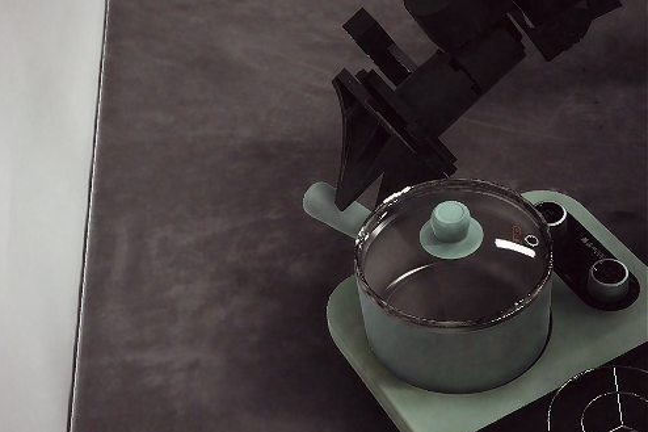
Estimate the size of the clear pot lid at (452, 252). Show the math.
True span ≈ 15.6 cm
Edges: (354, 252), (553, 252)
Span in the image = 553 − 354 = 199 px
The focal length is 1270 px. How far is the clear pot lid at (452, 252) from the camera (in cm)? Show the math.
Distance from the camera = focal length × true span / span in the image = 1270 × 15.6 / 199 = 99.6 cm
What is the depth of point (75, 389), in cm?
116.7
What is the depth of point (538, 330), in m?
1.012
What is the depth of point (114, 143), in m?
1.393
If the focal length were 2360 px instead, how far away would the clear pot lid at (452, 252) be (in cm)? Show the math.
Distance from the camera = focal length × true span / span in the image = 2360 × 15.6 / 199 = 185.0 cm
